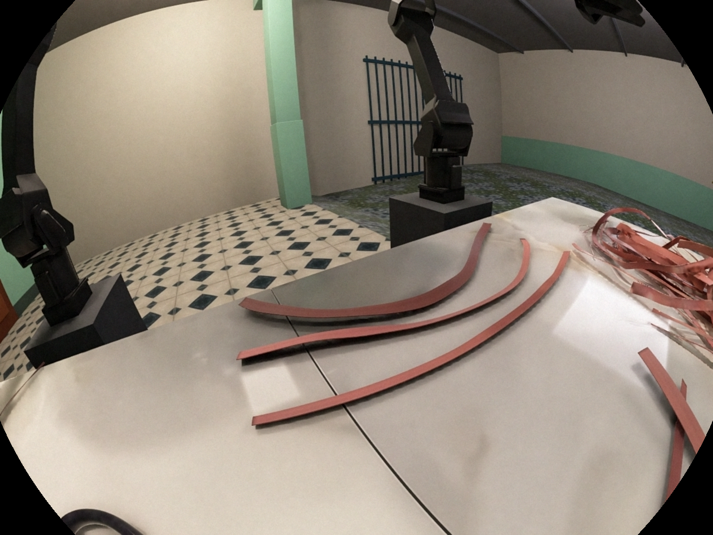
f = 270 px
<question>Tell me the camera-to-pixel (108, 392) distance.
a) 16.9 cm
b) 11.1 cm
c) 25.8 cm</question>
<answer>b)</answer>
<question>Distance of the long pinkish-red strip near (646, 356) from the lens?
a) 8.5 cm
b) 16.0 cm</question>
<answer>a)</answer>
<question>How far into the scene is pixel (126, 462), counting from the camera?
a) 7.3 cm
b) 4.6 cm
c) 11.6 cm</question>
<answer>a)</answer>
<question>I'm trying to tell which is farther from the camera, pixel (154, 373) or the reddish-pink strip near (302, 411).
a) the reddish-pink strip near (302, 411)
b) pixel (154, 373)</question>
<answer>b)</answer>
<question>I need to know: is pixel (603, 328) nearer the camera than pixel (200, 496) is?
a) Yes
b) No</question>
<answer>b)</answer>
